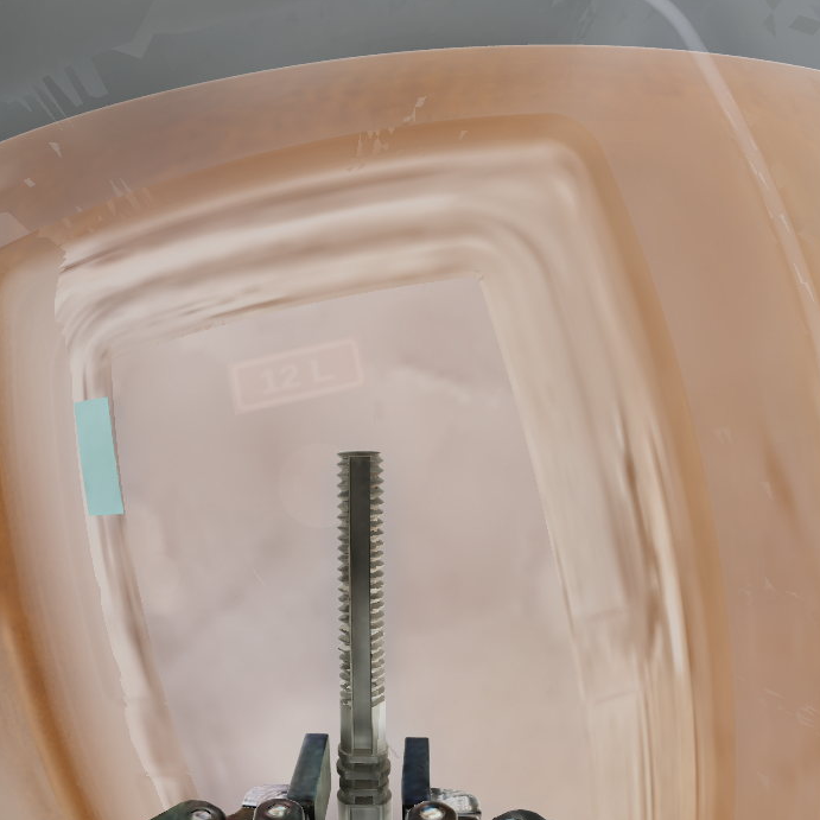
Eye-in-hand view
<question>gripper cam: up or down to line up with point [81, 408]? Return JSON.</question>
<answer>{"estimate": "up"}</answer>
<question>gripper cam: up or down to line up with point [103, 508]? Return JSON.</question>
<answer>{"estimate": "up"}</answer>
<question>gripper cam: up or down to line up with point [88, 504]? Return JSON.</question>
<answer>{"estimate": "up"}</answer>
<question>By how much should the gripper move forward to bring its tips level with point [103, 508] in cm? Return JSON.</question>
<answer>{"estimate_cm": 1.0}</answer>
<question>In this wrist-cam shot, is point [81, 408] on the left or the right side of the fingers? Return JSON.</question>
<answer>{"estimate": "left"}</answer>
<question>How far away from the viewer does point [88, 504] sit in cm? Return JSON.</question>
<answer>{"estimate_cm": 16.9}</answer>
